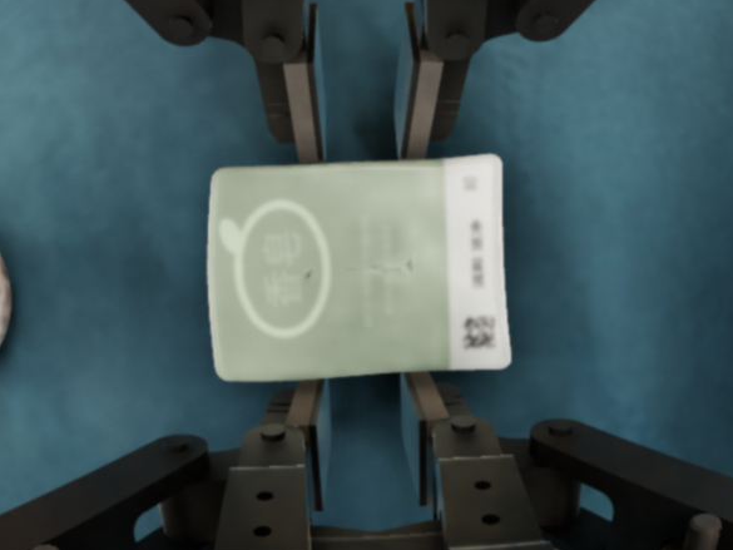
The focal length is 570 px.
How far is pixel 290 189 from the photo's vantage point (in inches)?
5.20

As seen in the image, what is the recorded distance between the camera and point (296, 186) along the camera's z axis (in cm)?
13.2

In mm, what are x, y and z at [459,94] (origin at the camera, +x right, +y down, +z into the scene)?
(22, -43, 129)

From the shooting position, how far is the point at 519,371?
0.164 meters

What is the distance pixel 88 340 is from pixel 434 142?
12.4 centimetres

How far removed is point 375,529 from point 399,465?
0.86 inches

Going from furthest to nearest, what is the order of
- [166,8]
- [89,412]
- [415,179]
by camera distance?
[89,412], [415,179], [166,8]

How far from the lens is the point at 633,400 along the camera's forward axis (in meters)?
0.163

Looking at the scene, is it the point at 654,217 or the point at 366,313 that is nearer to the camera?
the point at 366,313

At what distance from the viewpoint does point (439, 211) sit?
0.133 m

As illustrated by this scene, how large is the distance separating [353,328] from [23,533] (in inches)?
3.38

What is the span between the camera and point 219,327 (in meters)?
0.134

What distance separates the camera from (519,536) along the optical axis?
2.58 inches

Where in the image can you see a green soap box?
(380, 266)

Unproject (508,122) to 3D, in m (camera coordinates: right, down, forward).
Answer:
(0.044, -0.047, 0.168)

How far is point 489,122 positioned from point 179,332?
4.50 inches

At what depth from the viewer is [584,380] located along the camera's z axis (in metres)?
0.164

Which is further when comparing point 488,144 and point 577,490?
point 488,144
